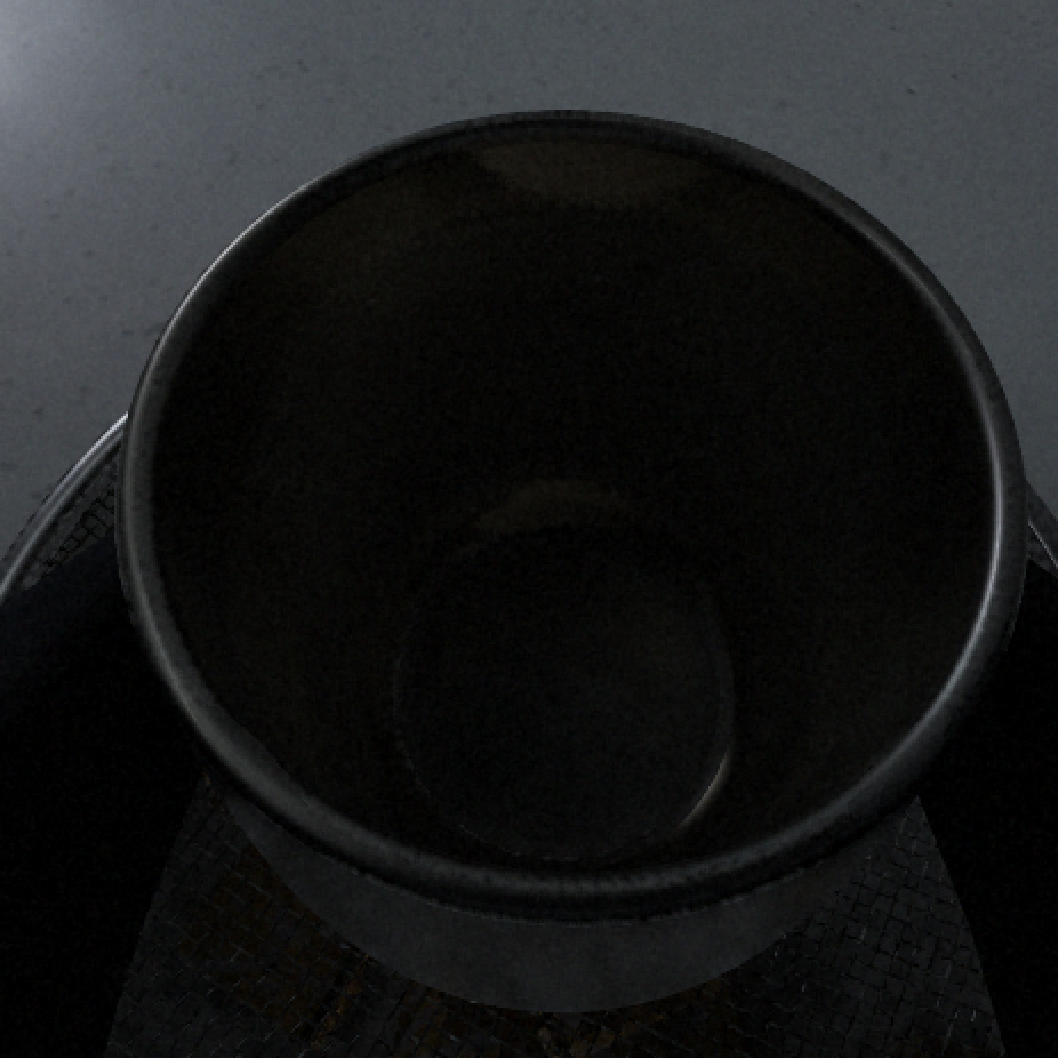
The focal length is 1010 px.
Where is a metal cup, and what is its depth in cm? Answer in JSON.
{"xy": [759, 533], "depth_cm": 13.2}
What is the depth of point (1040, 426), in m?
0.258
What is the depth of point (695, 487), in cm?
13.8
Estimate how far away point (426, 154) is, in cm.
9.1
